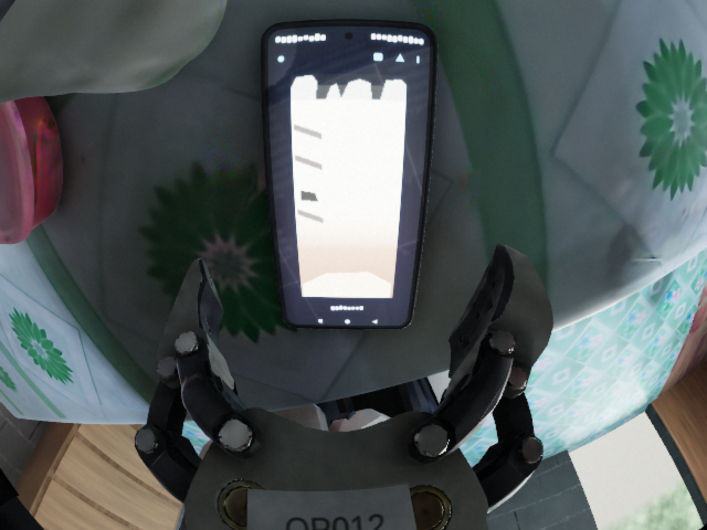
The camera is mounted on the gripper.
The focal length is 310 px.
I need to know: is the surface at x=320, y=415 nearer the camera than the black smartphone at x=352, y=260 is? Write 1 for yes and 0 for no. 0
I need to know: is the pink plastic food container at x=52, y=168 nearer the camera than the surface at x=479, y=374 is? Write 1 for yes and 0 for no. 0
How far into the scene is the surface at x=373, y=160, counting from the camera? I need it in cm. Around 13.3 cm.
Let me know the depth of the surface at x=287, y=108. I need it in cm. About 12.1 cm from the camera.
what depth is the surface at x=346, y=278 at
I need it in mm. That's 162 mm.
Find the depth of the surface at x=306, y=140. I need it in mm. Maybe 128 mm.
